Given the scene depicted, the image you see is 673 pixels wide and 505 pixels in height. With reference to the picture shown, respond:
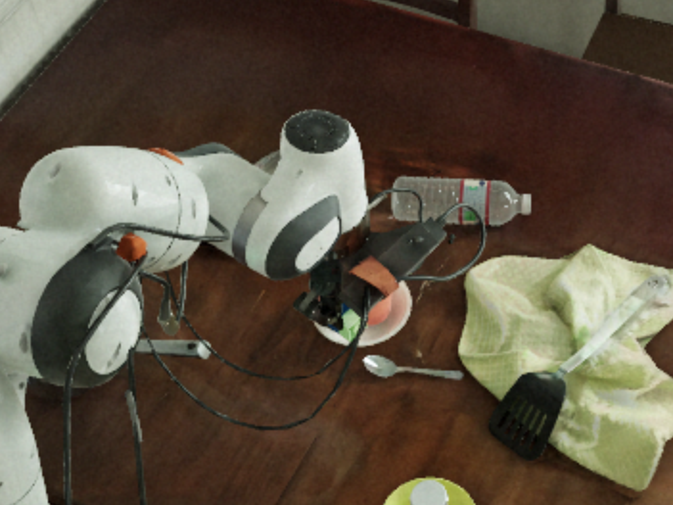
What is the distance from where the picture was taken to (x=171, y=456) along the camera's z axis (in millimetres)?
1780

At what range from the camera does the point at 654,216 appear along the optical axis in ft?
6.370

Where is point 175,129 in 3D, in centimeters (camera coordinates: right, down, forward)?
(-25.1, -19.1, 214.7)

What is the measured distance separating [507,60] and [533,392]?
66.4 cm

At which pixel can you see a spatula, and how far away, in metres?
(541, 394), 1.706 metres

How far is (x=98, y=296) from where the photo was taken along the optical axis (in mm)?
1037

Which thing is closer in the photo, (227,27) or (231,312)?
(231,312)

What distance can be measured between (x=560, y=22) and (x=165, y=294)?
198.9cm

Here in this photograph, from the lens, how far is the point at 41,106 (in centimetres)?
220.9

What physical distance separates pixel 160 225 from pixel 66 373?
17.8cm

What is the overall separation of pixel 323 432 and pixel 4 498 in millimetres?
748

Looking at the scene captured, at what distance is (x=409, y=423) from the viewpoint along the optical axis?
5.812 ft

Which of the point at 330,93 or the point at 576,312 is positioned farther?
the point at 330,93

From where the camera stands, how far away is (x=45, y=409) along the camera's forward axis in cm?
184.7

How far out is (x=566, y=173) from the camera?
2008mm

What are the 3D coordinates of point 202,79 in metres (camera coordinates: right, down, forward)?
(-0.215, -0.277, 2.210)

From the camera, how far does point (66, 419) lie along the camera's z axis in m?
1.009
